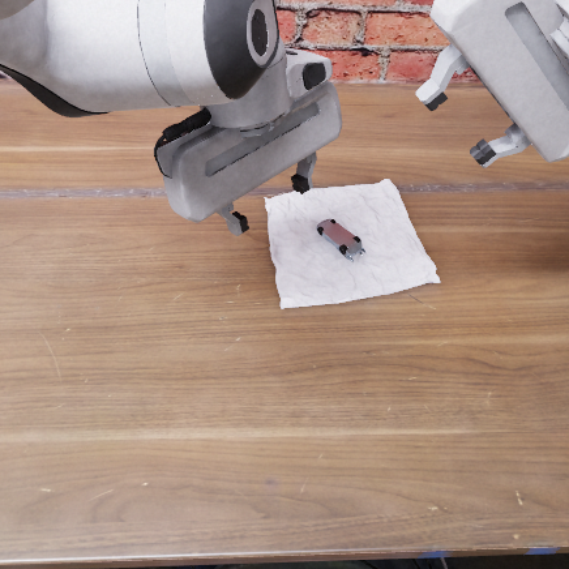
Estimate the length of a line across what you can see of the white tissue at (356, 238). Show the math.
Physical size ≈ 19.6 cm
Edge pixels: (271, 254), (414, 229)
Size in pixels = √((414 − 271)² + (254 − 229)²) = 145 px
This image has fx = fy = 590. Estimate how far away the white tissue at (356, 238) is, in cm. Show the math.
Depth = focal length × physical size ÷ size in pixels = 590 × 19.6 ÷ 145 = 79.8 cm
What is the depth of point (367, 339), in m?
0.69
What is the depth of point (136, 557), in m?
0.53
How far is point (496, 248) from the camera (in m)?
0.79
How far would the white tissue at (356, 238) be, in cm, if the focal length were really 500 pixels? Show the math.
Depth = focal length × physical size ÷ size in pixels = 500 × 19.6 ÷ 145 = 67.6 cm
